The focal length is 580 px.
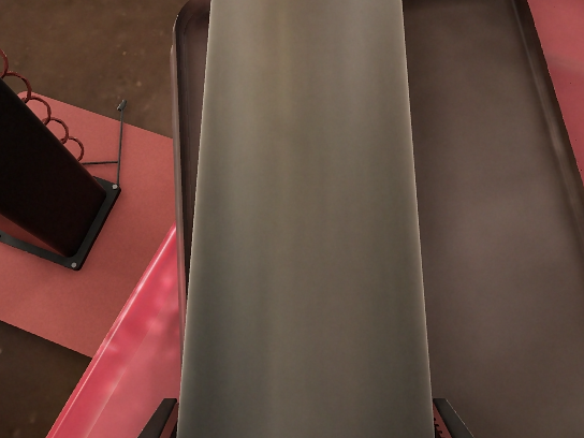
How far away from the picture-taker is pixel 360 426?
0.481 feet

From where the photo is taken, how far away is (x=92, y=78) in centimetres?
134.5

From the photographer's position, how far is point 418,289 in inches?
7.03

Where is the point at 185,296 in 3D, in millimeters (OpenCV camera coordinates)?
(-49, 35, 262)

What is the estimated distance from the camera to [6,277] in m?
1.147

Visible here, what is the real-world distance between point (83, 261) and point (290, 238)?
1.065m

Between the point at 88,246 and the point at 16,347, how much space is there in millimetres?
242

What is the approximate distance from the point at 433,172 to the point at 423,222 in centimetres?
2.7

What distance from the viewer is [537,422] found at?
0.242 m

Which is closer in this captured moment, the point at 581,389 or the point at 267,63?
the point at 267,63

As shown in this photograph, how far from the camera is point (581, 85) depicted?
31.9cm

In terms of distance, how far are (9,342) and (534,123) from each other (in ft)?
3.709

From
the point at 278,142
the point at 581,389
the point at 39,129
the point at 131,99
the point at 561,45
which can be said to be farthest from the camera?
the point at 131,99

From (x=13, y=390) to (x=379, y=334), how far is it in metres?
1.144

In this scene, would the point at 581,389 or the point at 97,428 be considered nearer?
the point at 581,389

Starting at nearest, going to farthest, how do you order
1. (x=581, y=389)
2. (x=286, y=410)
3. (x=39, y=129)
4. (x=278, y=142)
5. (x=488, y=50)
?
1. (x=286, y=410)
2. (x=278, y=142)
3. (x=581, y=389)
4. (x=488, y=50)
5. (x=39, y=129)

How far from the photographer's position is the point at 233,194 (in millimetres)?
177

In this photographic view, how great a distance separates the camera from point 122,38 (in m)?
1.380

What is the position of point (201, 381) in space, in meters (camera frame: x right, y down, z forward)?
(-0.026, 0.046, 0.162)

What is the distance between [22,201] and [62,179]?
0.333ft

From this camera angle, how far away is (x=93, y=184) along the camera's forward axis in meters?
1.119

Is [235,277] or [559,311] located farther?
[559,311]

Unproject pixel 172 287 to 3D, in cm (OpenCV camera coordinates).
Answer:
(-6.1, 3.5, 29.3)
